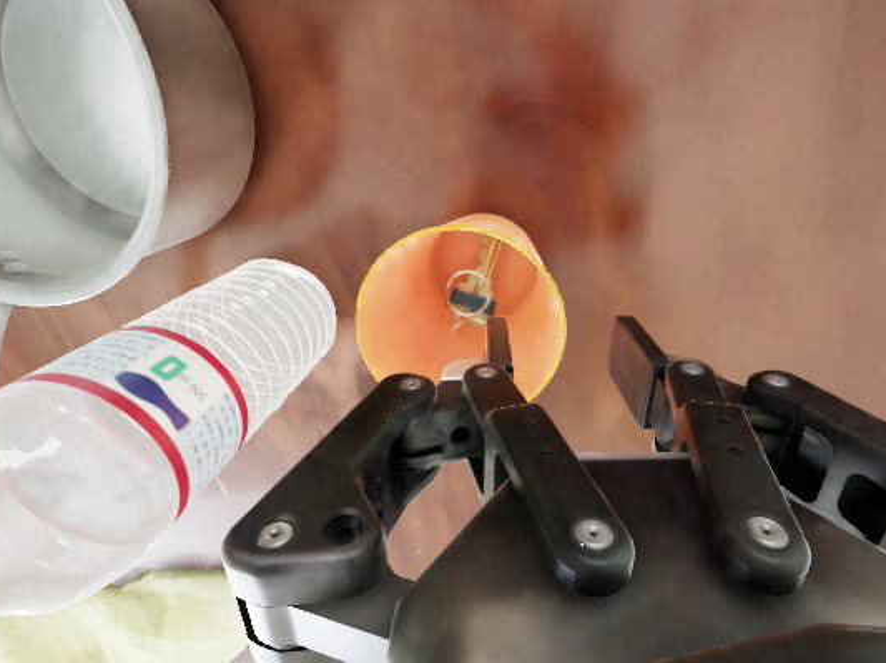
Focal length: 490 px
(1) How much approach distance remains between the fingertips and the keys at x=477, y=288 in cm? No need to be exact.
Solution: 7
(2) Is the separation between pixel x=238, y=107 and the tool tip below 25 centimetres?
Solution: yes
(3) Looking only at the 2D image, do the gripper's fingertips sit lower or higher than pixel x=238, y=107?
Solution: lower
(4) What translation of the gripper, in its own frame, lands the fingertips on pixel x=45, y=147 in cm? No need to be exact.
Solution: left 24 / up 6 / forward 12
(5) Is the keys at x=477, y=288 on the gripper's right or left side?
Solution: left
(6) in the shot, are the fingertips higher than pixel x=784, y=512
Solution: yes
